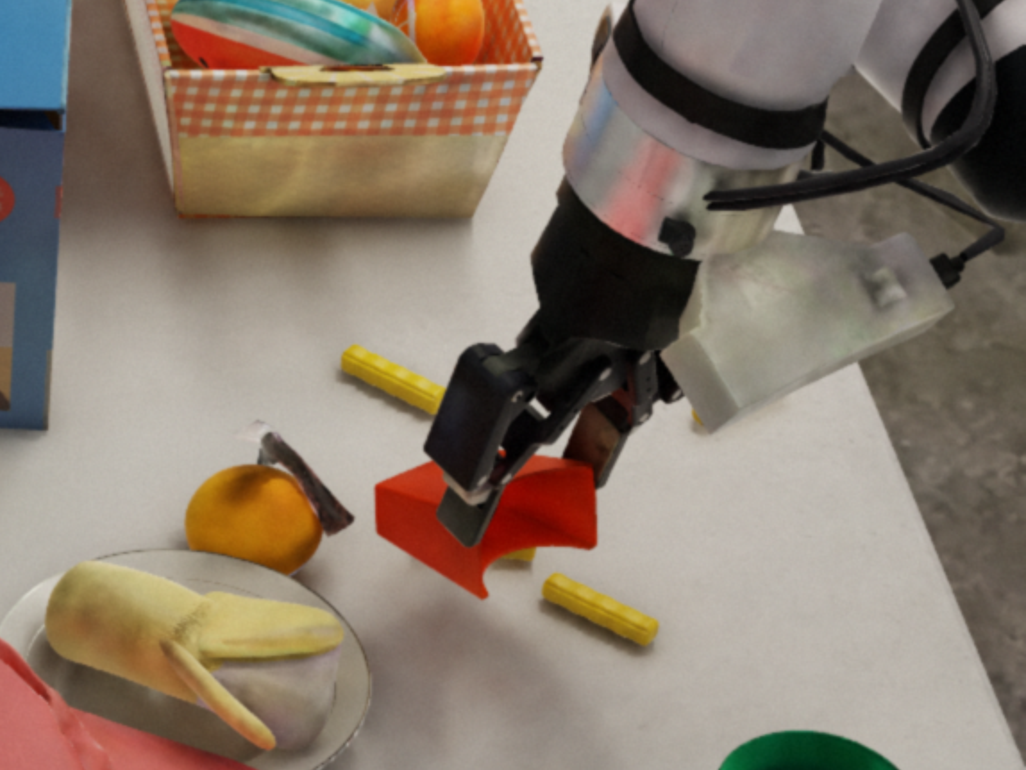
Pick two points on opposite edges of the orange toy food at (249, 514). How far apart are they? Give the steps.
Physical span ≈ 5.9 cm
Edges: (209, 551), (307, 463)
Apparent span = √((307 - 209)² + (551 - 463)²) = 132 px
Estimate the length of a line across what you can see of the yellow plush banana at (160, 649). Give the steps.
Physical span ≈ 12.2 cm
Edges: (45, 625), (333, 687)
Apparent span = √((333 - 45)² + (687 - 625)²) = 295 px
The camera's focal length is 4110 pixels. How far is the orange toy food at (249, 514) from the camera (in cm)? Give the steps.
Distance from the camera = focal length × physical span / apparent span = 4110 × 5.9 / 132 = 183.7 cm
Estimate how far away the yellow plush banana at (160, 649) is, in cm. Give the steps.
Distance from the camera = focal length × physical span / apparent span = 4110 × 12.2 / 295 = 170.0 cm
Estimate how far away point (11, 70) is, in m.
1.737
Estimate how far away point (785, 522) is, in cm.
182.5
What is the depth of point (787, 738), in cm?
156.5
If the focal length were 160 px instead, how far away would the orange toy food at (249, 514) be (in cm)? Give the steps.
Distance from the camera = focal length × physical span / apparent span = 160 × 5.9 / 132 = 7.2 cm
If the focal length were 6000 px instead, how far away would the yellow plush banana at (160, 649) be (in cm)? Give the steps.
Distance from the camera = focal length × physical span / apparent span = 6000 × 12.2 / 295 = 248.1 cm
